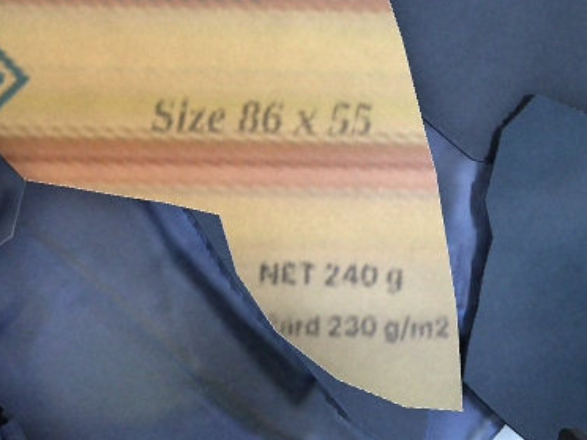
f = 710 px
### So is the spot at 136,434 further from the camera than 6 inches, would you say? (Y/N)
Y

### Depth to the spot at 90,396, please. Answer in inches. Just the number.
8.0

### Estimate depth: the spot at 329,396. Answer in inches. Just the number.
8.1

### What is the direct line distance between the spot at 329,396 and the spot at 90,396 (inches)? Just the number.
2.7

### Where along the depth axis is the spot at 557,67, counting from the camera (inches)? Just the number.
8.1

### How far away from the viewer does the spot at 341,153 sit (inches)? Just the number.
7.9

### Along the viewing direction, how far away is the spot at 243,281 (inches)? Just the number.
7.8

### Find out if the spot at 554,248 is farther than 6 inches from the camera
(Y/N)
Y

